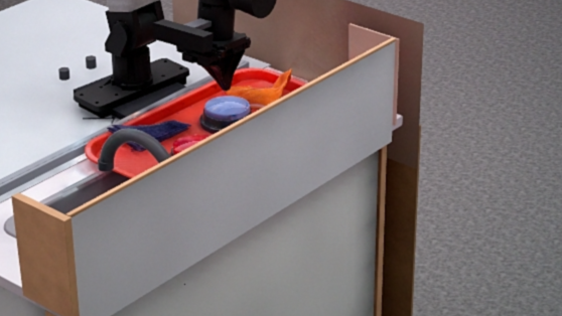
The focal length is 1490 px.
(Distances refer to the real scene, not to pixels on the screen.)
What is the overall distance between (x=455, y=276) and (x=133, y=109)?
46.39 inches

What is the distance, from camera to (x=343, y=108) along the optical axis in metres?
2.25

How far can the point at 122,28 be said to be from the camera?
236.0 cm

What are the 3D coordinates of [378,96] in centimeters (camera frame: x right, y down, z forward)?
(15.1, -9.6, 231.7)

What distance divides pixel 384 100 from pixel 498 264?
45.08 inches

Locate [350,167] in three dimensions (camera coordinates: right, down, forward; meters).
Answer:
(0.111, 0.015, 2.355)

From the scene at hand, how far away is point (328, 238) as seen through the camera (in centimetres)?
236.8

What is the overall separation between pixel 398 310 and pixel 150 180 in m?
0.80

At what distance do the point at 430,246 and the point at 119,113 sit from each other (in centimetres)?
124.9

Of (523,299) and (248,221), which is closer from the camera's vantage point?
(248,221)

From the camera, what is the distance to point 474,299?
10.683 ft

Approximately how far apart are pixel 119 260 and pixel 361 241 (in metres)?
0.61

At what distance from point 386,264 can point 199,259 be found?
0.59m

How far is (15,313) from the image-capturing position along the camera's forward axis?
201.5 centimetres

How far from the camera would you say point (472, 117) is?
4.02 m

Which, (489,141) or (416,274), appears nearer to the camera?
(416,274)

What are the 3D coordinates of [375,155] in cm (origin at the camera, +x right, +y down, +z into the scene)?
(15.2, -0.4, 240.1)

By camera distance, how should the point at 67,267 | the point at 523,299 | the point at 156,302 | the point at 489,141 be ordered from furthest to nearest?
the point at 489,141 → the point at 523,299 → the point at 156,302 → the point at 67,267

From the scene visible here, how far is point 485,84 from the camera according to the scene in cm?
420.0

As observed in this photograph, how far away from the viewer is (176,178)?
1986 mm

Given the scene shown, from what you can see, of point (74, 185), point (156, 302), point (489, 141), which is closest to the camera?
point (156, 302)

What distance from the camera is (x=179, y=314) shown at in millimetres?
2120

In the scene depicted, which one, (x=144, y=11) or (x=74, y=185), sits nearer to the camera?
(x=74, y=185)
